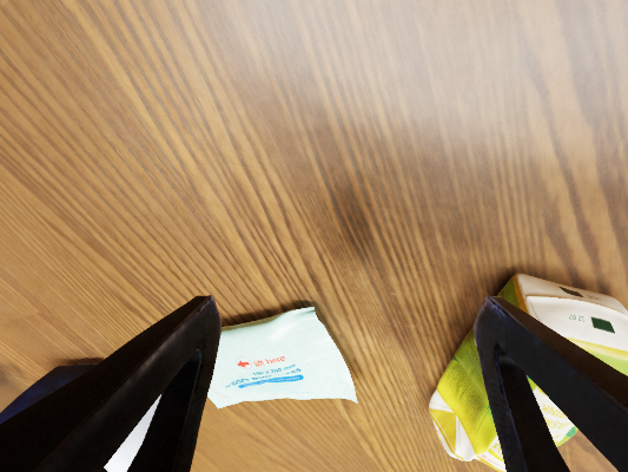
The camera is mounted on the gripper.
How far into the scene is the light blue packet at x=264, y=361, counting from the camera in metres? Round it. 0.21 meters
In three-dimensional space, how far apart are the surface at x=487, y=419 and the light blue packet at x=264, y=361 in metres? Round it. 0.13 meters
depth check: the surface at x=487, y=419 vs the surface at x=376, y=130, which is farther the surface at x=487, y=419
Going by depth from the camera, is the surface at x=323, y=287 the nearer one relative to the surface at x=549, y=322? no
